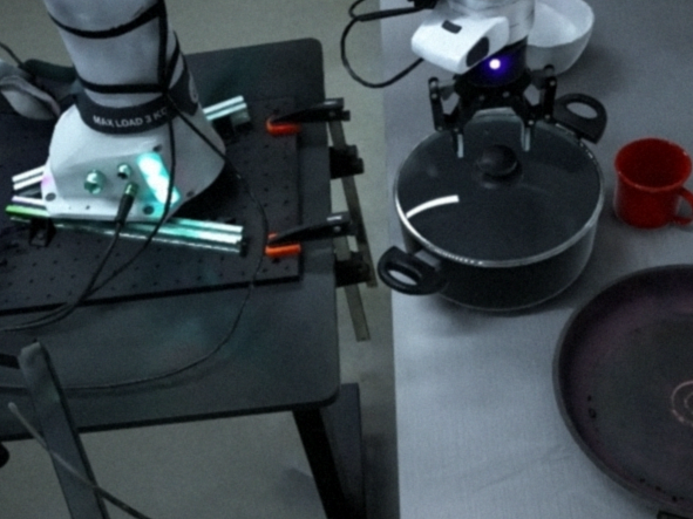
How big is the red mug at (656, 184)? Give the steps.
Real size ≈ 11.2 cm
Edge pixels: (656, 138), (656, 228)
Apparent size = 228 - 138 = 90 px
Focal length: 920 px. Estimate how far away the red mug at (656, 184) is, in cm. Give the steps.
Depth = focal length × real size / apparent size = 920 × 11.2 / 90 = 114.5 cm
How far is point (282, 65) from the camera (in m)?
1.291
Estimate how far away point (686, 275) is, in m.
1.064
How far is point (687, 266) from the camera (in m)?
1.057
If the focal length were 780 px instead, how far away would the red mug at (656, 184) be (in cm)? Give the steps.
Depth = focal length × real size / apparent size = 780 × 11.2 / 90 = 97.1 cm
